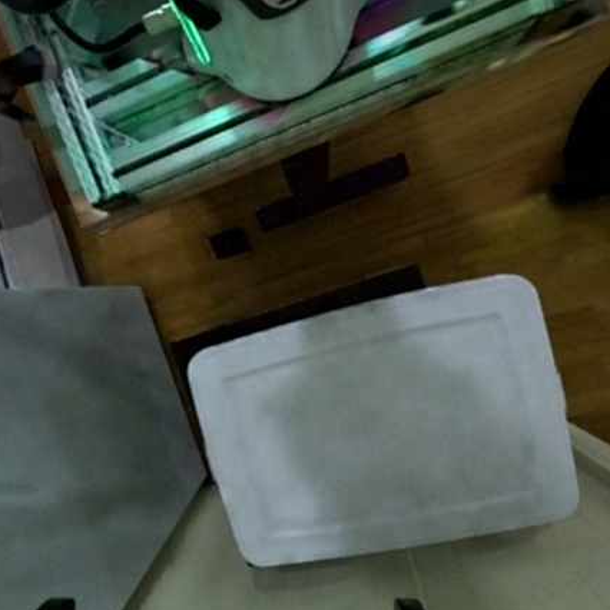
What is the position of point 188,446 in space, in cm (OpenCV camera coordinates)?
(-41.0, 49.8, 107.9)

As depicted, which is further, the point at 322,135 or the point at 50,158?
the point at 50,158

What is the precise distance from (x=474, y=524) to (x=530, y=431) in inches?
7.07

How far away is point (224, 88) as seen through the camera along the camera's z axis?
0.374 m

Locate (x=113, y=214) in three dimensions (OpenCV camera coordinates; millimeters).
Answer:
(-231, -103, 384)

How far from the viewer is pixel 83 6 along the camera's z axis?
1.148ft

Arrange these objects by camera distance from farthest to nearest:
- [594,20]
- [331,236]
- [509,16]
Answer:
[331,236] → [594,20] → [509,16]

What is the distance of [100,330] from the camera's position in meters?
0.859

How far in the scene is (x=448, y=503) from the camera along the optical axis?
542 millimetres

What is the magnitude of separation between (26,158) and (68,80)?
3.464 feet

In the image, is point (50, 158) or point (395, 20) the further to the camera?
point (50, 158)

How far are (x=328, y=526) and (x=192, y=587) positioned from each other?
44.8 centimetres

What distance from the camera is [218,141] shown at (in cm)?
33.9

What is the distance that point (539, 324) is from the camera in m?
0.516

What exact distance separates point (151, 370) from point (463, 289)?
0.925 metres

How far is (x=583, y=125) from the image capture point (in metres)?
1.003

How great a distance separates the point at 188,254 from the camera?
1.140 m
